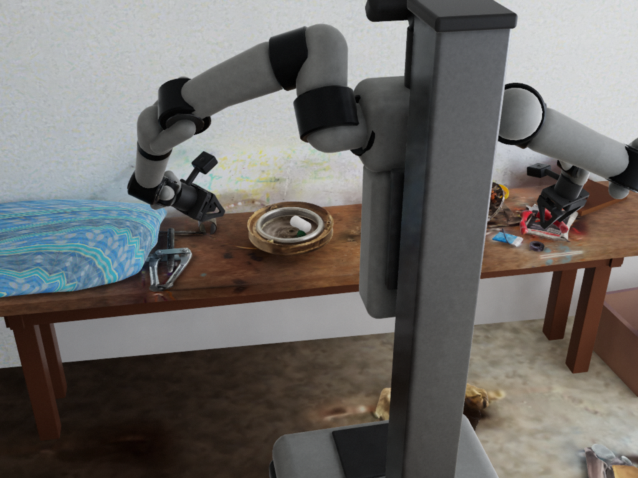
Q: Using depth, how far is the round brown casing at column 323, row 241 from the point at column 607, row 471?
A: About 0.92 m.
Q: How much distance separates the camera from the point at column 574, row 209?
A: About 1.82 m.
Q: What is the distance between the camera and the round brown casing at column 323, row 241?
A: About 1.84 m.
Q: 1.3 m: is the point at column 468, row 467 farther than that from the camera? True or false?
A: True.
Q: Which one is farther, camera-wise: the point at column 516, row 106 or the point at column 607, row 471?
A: The point at column 607, row 471.
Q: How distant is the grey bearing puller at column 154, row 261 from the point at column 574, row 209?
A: About 1.00 m.
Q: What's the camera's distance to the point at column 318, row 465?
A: About 1.68 m.
